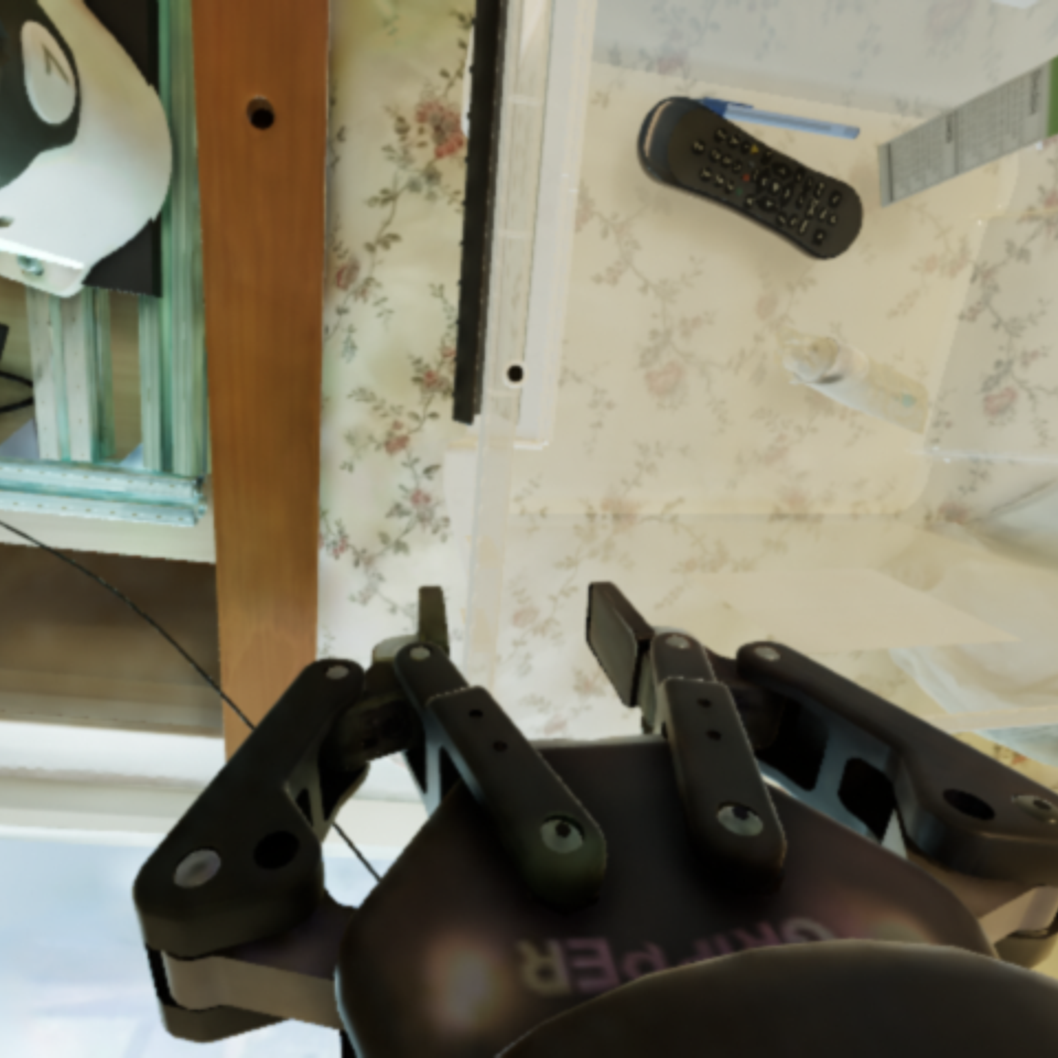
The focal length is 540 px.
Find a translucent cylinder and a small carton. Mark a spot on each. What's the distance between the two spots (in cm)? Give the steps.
Translucent cylinder: at (796, 360), depth ≈ 43.2 cm
Small carton: at (946, 150), depth ≈ 39.4 cm
Difference across the image ≈ 16.3 cm
Depth difference = 43.2 - 39.4 = 3.8 cm
Straight-line distance = √(difference across the image² + depth difference²) = √(16.3² + 3.8²) = 16.7 cm
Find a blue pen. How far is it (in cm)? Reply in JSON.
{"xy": [754, 115], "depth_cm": 39.8}
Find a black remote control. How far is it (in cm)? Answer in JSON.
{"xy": [743, 170], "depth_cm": 39.0}
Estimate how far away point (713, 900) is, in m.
0.070
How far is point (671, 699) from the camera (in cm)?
10.1
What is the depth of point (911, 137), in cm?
40.2
